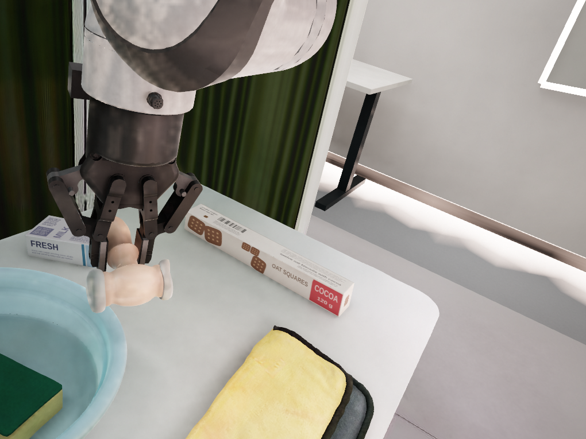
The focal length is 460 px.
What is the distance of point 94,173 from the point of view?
388 mm

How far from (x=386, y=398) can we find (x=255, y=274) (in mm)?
279

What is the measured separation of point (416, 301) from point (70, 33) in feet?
2.804

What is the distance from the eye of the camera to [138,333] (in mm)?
584

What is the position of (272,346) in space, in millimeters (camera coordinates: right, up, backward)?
(-26, -160, -580)

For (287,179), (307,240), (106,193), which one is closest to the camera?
(106,193)

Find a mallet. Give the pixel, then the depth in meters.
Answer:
(120, 291), 0.399 meters

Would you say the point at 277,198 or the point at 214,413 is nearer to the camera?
the point at 214,413

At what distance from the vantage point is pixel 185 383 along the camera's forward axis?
53.5cm

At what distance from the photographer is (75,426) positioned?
354 mm

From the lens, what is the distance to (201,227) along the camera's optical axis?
2.563 feet

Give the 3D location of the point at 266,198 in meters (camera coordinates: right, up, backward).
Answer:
(-0.075, 0.060, -1.302)

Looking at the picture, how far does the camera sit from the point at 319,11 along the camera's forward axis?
0.297 meters

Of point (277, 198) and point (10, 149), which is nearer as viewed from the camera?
point (10, 149)

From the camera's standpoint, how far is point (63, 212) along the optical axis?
393 mm

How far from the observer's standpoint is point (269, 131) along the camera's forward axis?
1188 mm

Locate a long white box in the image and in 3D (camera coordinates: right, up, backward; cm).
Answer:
[288,262], at (-0.7, -6.7, -71.6)

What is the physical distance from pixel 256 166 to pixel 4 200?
0.588 metres
